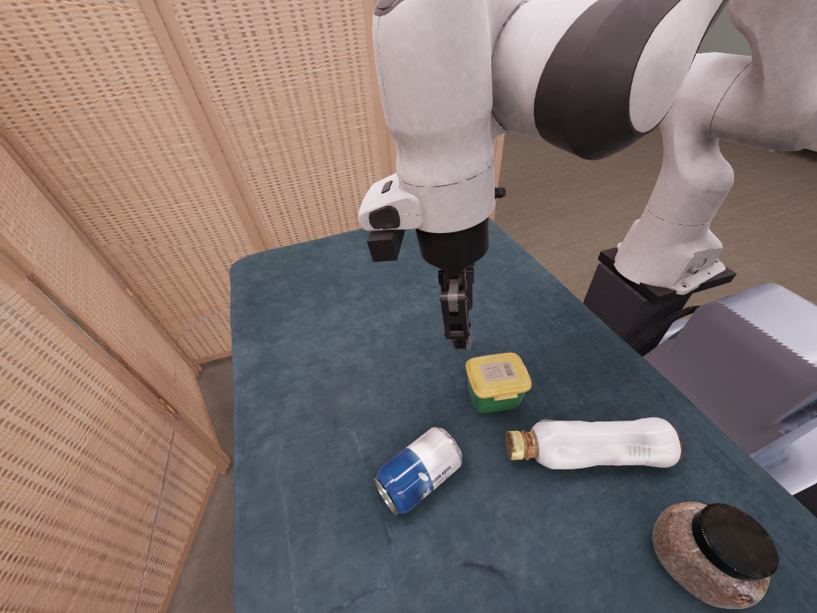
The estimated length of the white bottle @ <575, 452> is 8 inches.
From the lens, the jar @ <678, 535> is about 15 inches away.
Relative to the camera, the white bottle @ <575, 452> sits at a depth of 18 inches.
